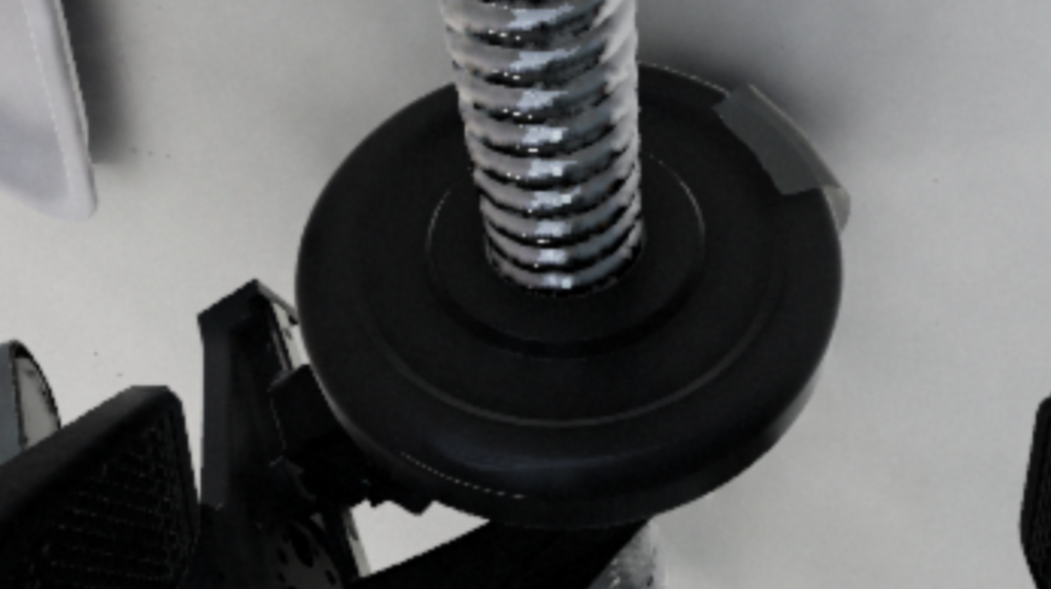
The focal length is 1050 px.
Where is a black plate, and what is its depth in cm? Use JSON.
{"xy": [651, 426], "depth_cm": 15.5}
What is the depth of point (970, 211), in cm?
20.5
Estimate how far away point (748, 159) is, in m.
0.19
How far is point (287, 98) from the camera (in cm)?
28.0
